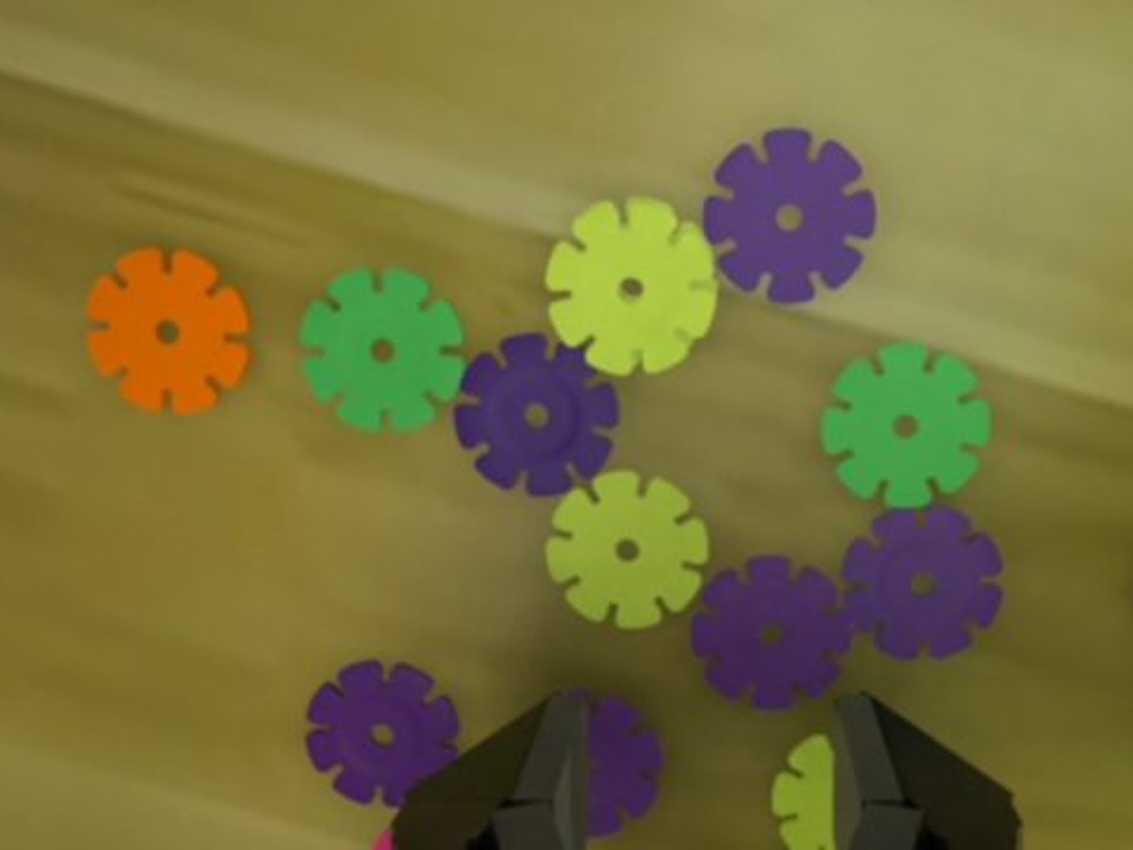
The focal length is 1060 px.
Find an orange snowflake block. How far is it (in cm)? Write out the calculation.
Pixel: (126, 338)
Edge pixels: (89, 330), (247, 330)
Apparent size = 247 - 89 = 158 px
Real size ~ 3.1 cm
Depth = focal length * real size / apparent size = 1060 * 3.1 / 158 = 20.8 cm
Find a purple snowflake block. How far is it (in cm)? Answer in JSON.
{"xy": [751, 201], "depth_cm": 20.0}
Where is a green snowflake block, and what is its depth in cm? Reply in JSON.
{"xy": [364, 397], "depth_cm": 20.8}
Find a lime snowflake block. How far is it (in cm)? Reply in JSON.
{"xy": [621, 327], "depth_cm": 20.2}
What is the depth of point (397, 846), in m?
0.14
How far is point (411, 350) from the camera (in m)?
0.21
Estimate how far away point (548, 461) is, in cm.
20.9
